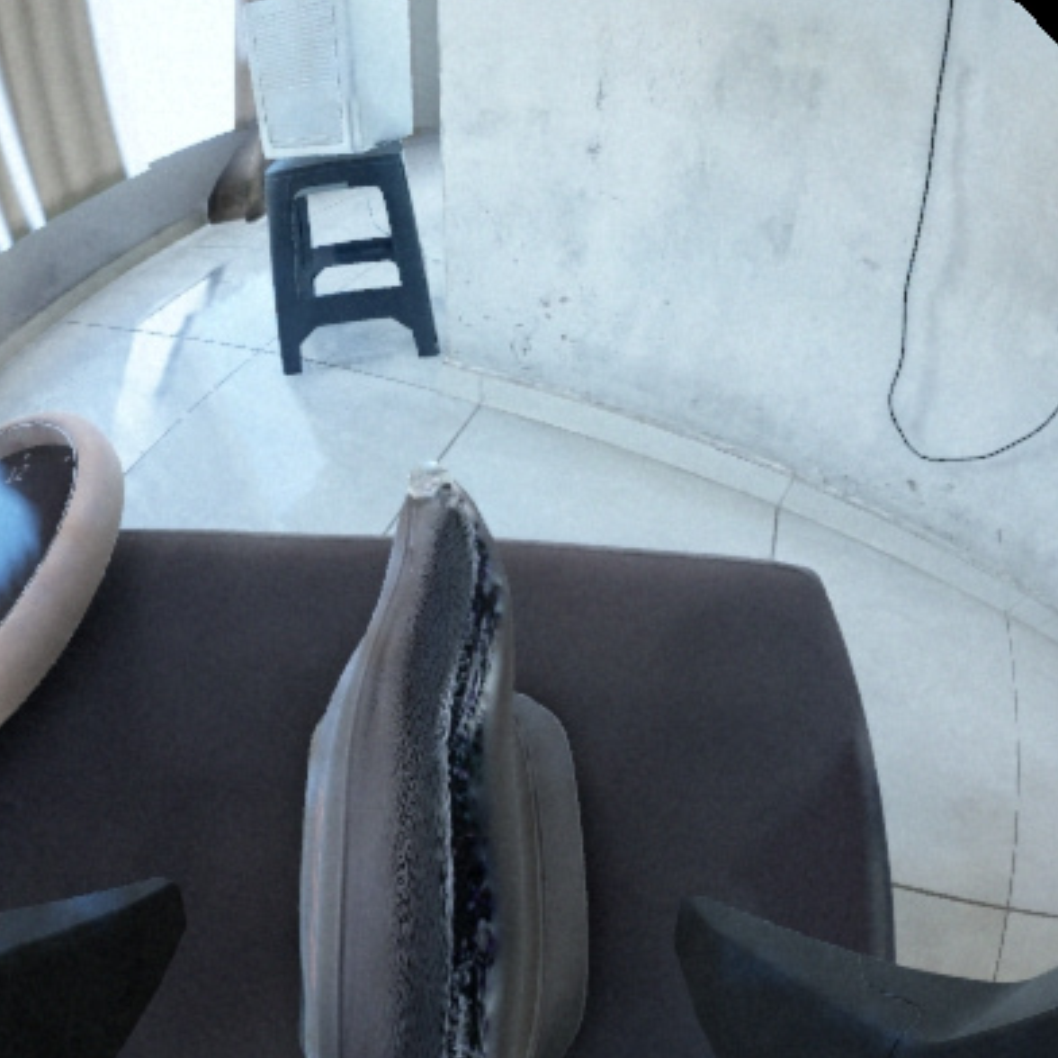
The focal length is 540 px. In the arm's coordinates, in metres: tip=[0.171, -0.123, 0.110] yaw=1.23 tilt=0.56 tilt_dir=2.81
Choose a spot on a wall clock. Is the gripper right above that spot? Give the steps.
Wall clock: at (4, 622)
Spot straight below the gripper: (447, 919)
Gap right in the picture ≈ -0.207 m
Gap up in the picture ≈ 0.089 m
Picture right, in the arm's axes = (cos(yaw), sin(yaw)) = (cos(1.23), sin(1.23)) = (0.334, 0.942)
Picture up, in the arm's axes = (-sin(yaw), cos(yaw)) = (-0.942, 0.334)
Move = gap right · picture right + gap up · picture up = -0.207 · (0.334, 0.942) + 0.089 · (-0.942, 0.334) = (-0.153, -0.165) m
Goal = tip + move = (0.171, -0.123) + (-0.153, -0.165) = (0.018, -0.288) m
Distance to move = √((-0.153)² + (-0.165)²) = 0.225 m
Lined up (within 0.02 m)? 0.225 ≥ 0.02, so no
